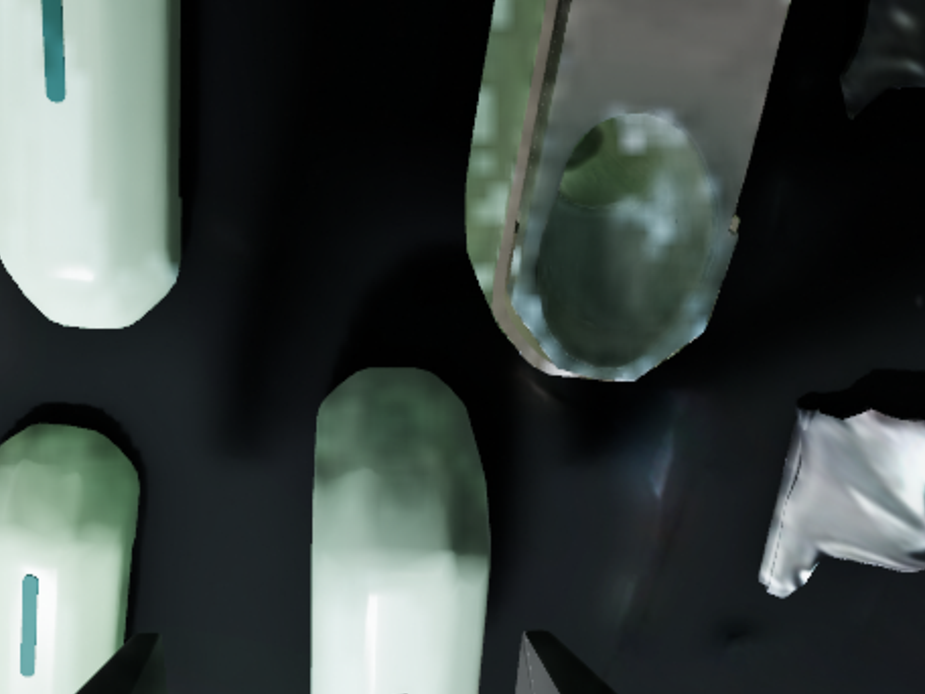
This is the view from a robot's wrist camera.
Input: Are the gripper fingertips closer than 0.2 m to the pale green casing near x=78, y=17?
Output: Yes.
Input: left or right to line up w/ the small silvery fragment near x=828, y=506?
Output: Right.
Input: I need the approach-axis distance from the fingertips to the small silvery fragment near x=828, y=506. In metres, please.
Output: 0.020 m.
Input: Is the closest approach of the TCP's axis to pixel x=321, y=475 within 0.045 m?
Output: Yes.
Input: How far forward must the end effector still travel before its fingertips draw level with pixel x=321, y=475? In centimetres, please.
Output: 0.7 cm.
